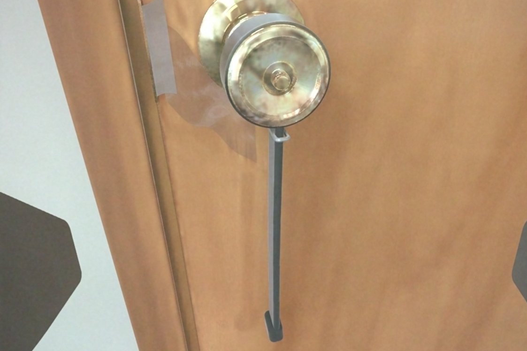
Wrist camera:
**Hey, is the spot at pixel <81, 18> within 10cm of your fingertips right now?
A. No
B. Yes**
A

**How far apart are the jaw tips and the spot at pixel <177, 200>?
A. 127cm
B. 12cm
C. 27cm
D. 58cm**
C

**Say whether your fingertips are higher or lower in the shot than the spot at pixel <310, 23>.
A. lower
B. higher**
A

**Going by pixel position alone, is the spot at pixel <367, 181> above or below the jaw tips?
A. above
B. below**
A

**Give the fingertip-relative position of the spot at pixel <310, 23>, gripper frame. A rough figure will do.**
Right 1cm; up 1cm; forward 24cm.

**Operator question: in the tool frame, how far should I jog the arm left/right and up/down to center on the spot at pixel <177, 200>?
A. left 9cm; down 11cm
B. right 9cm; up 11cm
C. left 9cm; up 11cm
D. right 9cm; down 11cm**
A

